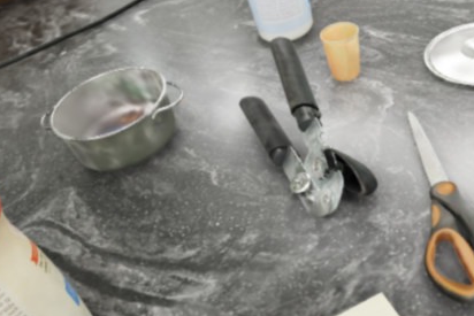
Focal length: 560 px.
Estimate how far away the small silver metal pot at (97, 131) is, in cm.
57.9
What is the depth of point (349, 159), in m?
0.48
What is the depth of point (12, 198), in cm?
57.7
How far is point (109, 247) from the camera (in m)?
0.50
